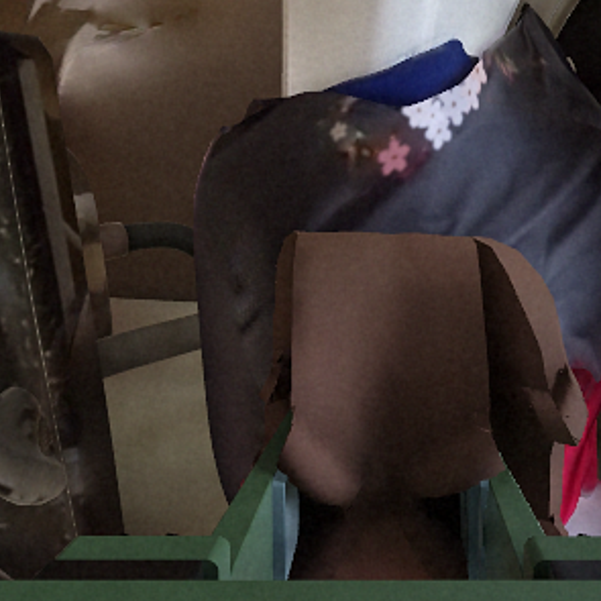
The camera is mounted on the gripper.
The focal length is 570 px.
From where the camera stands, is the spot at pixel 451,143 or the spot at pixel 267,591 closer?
the spot at pixel 267,591
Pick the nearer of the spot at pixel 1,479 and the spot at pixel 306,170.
the spot at pixel 306,170
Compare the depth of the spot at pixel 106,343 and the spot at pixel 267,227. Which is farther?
the spot at pixel 106,343
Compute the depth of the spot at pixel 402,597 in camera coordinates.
3.0 inches
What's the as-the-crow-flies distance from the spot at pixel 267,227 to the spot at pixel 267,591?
5.9 inches
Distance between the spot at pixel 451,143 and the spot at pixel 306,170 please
2.4 inches
